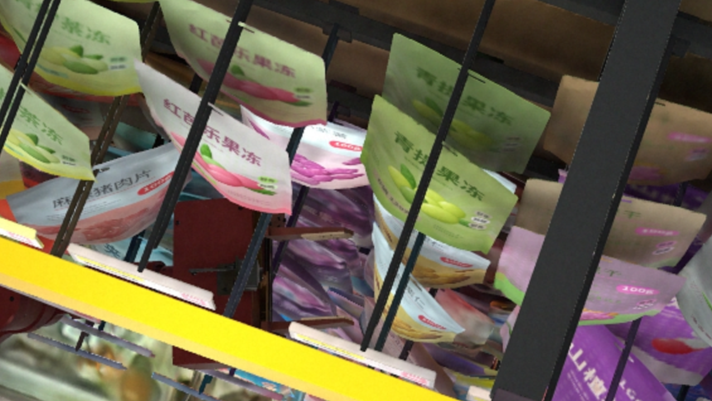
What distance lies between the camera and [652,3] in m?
1.53

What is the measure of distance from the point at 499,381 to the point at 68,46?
558 mm

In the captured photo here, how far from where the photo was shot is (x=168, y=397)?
3023mm

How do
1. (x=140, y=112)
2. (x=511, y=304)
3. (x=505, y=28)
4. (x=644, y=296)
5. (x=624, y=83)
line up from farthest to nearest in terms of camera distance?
1. (x=140, y=112)
2. (x=511, y=304)
3. (x=505, y=28)
4. (x=644, y=296)
5. (x=624, y=83)

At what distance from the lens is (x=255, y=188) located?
1.92 metres

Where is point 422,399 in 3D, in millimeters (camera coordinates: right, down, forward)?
(39, 116, 1488)

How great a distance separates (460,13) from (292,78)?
0.644ft

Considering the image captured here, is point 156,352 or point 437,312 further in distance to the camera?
point 156,352

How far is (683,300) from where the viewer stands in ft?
6.50

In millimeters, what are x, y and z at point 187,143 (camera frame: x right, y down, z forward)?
(-117, -40, 1776)

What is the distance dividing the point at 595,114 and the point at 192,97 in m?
0.40

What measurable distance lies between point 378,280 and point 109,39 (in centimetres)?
40.4

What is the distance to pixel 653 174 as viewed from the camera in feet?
6.42

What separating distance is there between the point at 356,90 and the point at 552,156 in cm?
19.5

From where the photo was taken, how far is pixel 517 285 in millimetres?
1918

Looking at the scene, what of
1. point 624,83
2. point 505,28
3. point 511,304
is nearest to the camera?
point 624,83

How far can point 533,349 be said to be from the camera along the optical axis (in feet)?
4.90

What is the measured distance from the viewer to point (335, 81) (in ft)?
7.89

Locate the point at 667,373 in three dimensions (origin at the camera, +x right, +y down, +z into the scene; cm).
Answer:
(27.6, 15.4, 226.9)

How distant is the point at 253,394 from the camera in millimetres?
3036

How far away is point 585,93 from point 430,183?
133mm

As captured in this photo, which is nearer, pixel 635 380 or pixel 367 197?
pixel 635 380

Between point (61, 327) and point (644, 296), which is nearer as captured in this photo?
point (644, 296)
